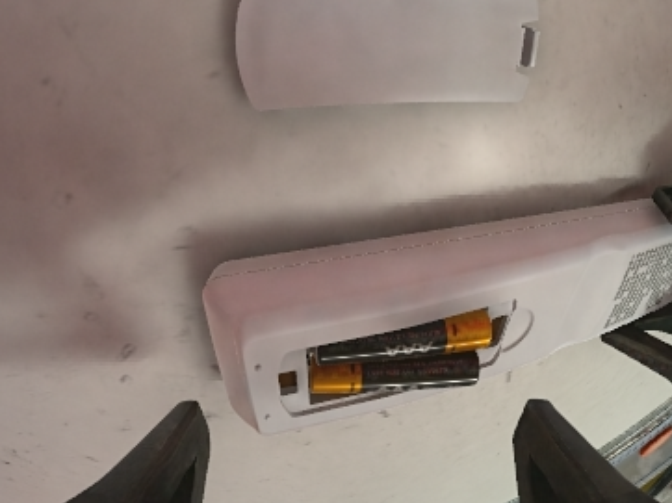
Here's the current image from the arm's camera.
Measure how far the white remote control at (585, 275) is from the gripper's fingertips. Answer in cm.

7.5 cm

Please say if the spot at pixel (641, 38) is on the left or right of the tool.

right

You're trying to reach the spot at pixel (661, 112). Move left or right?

right

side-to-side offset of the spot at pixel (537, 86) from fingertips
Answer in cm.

4.1 cm right

